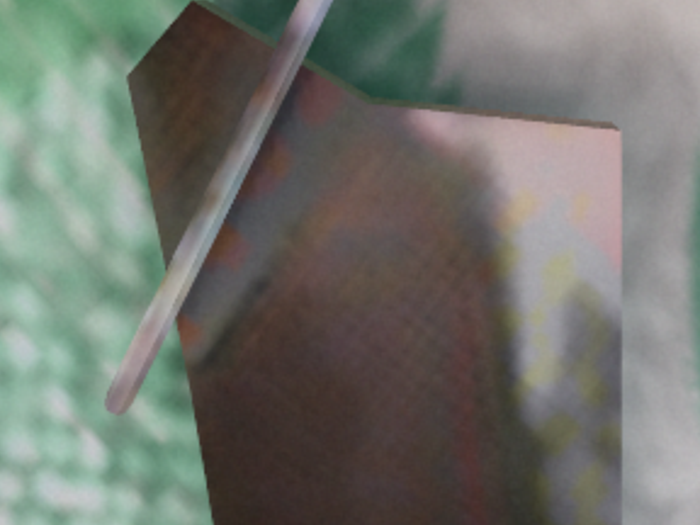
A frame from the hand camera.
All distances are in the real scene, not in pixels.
[request] Quick check: how far is the spot at (251,341) from the spot at (234,25)? Round it.
[reply] 1 inch
[request] Estimate the camera's range to the short flat metal bar at (404,275). Round it.
[reply] 4 inches
[request] Is the spot at (329,273) less than 4.7 inches from the camera?
[reply] yes
[request] Quick one: depth of the spot at (234,25)? Round it.
[reply] 4 inches
